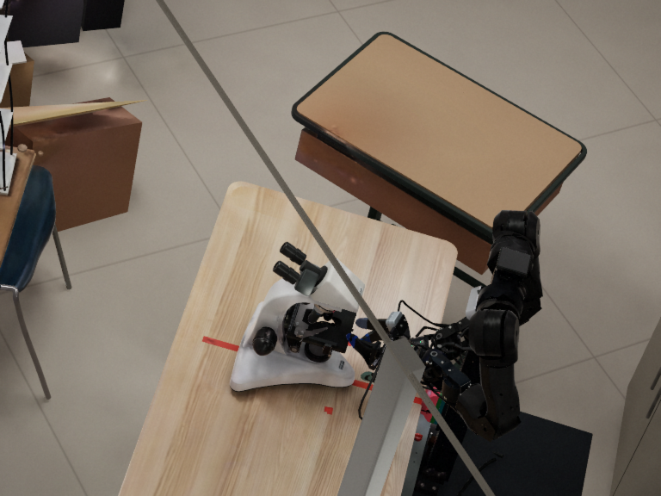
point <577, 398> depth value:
5.69 metres
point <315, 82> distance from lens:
6.40 metres
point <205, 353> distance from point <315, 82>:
1.98 metres
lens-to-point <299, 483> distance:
4.39 metres
